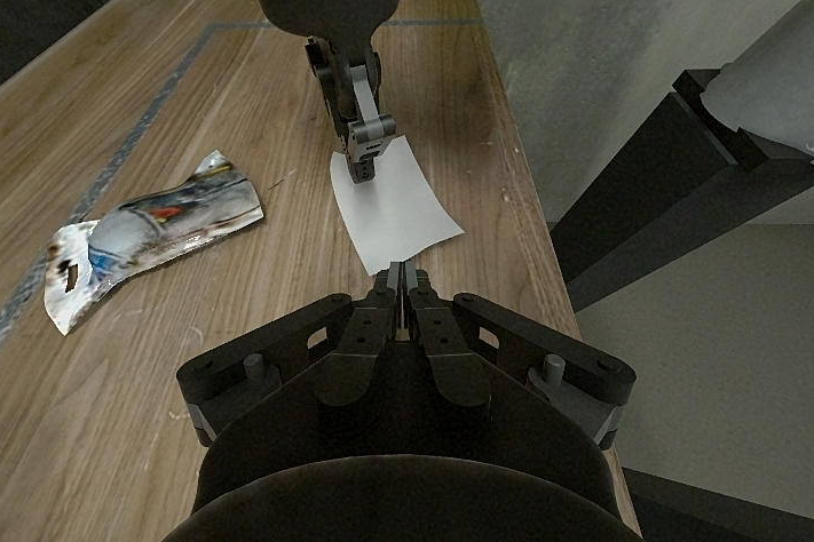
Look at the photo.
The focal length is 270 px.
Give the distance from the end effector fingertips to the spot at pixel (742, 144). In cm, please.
43.0 centimetres
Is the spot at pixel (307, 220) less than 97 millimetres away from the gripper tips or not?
no
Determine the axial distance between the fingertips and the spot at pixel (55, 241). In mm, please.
98 millimetres
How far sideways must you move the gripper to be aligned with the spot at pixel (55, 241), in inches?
12.8 inches left
